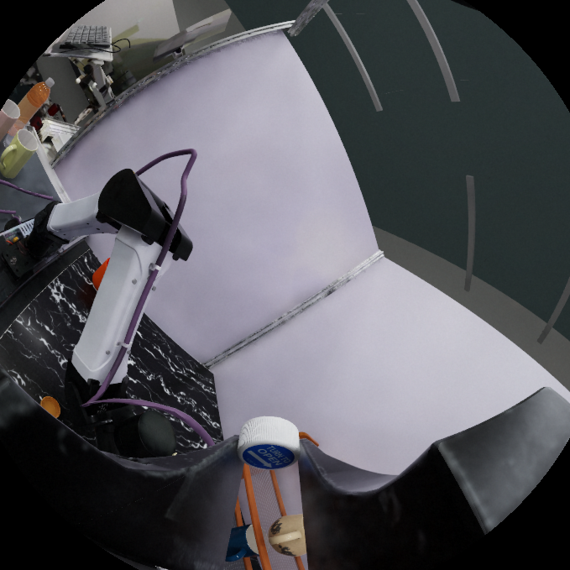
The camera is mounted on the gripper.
### Which is closer to the camera if you compare the point at (74, 273) and the point at (215, 372)?
the point at (74, 273)

### how far apart the point at (353, 190) and the point at (342, 432)
around 83.8 cm

### From the point at (74, 273), how far is the white bottle cap near (267, 436)?
around 65.8 cm

### Which is closer to where the photo was taken from, the white bottle cap near (267, 436) or the point at (152, 305)?
the white bottle cap near (267, 436)

### Does the point at (353, 190) appear deeper in the image than the point at (143, 169)? (yes/no)
yes

### distance from camera to the point at (342, 432)?
around 52.3 cm

### What is the Euclidean distance between the point at (225, 265) and the point at (215, 372)?
around 48.5 cm

### Need depth of the point at (225, 265) from the camera.
around 79.0 cm

